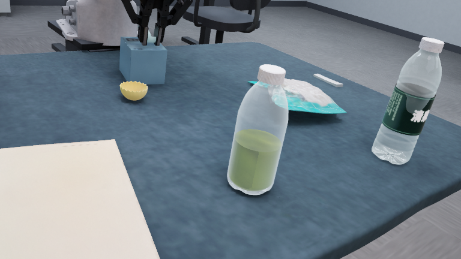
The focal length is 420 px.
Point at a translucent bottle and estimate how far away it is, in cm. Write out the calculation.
Pixel: (251, 141)
Endpoints: (247, 194), (269, 84)
Size in pixels = √((269 − 247)² + (194 − 84)²) = 112 px
Real size ≈ 13.8 cm
Depth = focal length × real size ÷ size in pixels = 420 × 13.8 ÷ 112 = 51.8 cm
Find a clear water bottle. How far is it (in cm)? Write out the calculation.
Pixel: (409, 95)
Endpoints: (388, 160), (430, 52)
Size in pixels = √((430 − 388)² + (160 − 52)²) = 116 px
Real size ≈ 17.2 cm
Depth = focal length × real size ÷ size in pixels = 420 × 17.2 ÷ 116 = 62.3 cm
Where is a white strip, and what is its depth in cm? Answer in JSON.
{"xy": [322, 77], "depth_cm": 99.9}
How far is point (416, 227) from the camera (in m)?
1.801
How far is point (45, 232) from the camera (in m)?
0.392
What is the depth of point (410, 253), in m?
1.639
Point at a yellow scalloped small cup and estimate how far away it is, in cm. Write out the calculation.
Pixel: (130, 90)
Endpoints: (120, 90), (147, 90)
Size in pixels = 147 − 120 = 27 px
Real size ≈ 4.4 cm
Depth = focal length × real size ÷ size in pixels = 420 × 4.4 ÷ 27 = 68.4 cm
